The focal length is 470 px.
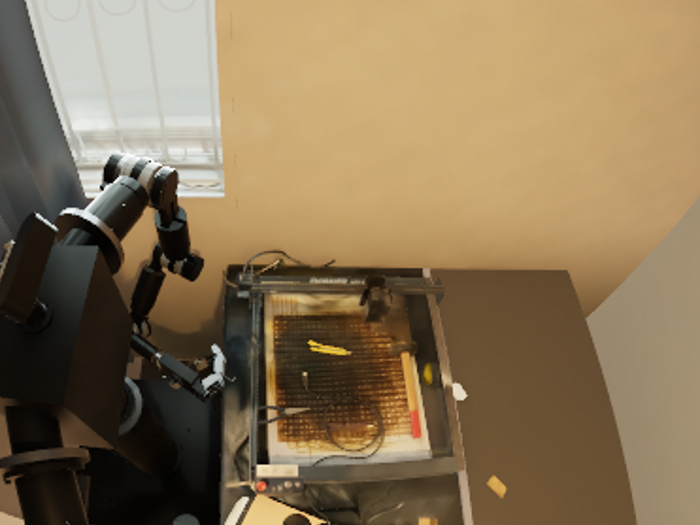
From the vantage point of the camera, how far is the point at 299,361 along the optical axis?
1297 mm

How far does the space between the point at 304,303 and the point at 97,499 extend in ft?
3.255

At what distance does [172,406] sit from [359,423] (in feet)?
2.396

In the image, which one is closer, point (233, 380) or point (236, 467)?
point (236, 467)

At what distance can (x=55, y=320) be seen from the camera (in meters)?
0.617

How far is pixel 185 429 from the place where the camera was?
148.7cm

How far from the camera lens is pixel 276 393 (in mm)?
1229

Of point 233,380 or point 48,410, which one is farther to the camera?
point 233,380

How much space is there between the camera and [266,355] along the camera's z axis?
4.231 feet

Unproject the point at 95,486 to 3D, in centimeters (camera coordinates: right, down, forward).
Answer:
(-84.9, 77.9, 129.5)

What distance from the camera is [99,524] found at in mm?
1223

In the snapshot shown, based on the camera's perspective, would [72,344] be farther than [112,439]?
No

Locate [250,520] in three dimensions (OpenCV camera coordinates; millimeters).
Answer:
(-225, 624, 986)

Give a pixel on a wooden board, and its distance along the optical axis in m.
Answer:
[265, 520], 0.995 m

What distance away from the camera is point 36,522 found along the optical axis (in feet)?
1.588

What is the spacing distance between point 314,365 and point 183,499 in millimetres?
668

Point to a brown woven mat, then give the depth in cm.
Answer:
(325, 320), 138.9 cm

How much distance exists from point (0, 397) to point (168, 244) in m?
0.625

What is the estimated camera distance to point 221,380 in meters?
1.184
